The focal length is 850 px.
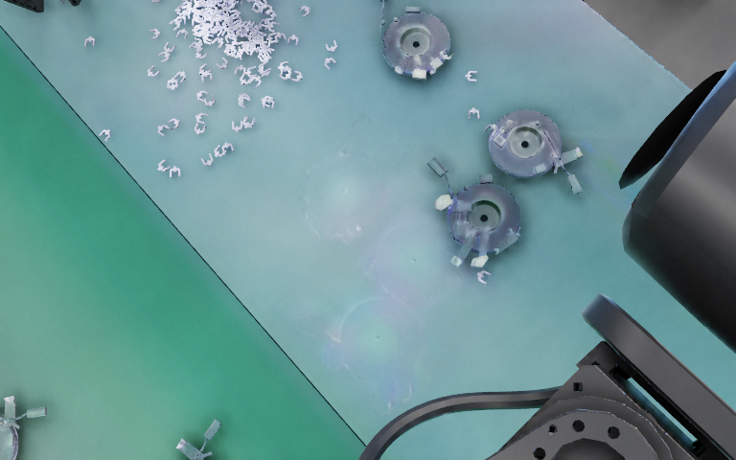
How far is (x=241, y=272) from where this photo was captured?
0.507 m

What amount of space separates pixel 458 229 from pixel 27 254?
26.8 cm

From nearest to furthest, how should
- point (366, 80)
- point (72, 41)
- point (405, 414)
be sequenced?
point (405, 414) < point (366, 80) < point (72, 41)

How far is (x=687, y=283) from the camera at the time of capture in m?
0.244

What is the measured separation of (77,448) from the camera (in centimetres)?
49.3

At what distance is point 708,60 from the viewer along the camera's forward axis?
0.918 meters

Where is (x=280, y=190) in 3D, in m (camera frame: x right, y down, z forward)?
(-0.053, -0.024, 0.518)

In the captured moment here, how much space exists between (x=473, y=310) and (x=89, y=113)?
0.277 metres

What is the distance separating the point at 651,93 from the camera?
503 mm

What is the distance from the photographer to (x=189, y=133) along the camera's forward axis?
21.16 inches

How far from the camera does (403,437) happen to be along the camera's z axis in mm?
467

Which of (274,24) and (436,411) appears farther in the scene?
(274,24)

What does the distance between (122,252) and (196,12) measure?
6.43 inches

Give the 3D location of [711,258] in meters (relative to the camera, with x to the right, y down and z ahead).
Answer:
(0.093, 0.008, 0.232)

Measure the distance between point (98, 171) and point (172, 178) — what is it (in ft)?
0.168

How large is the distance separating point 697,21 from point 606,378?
0.816 metres

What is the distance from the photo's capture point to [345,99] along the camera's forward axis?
529 mm

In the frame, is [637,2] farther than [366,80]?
Yes

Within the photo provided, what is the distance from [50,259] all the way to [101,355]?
0.234ft

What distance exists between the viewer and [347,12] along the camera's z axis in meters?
0.546

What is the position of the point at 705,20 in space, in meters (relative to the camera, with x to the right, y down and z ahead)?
(0.368, -0.228, 0.932)

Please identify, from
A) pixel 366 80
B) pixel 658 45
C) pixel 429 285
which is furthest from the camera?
pixel 658 45

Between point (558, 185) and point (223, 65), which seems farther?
point (223, 65)
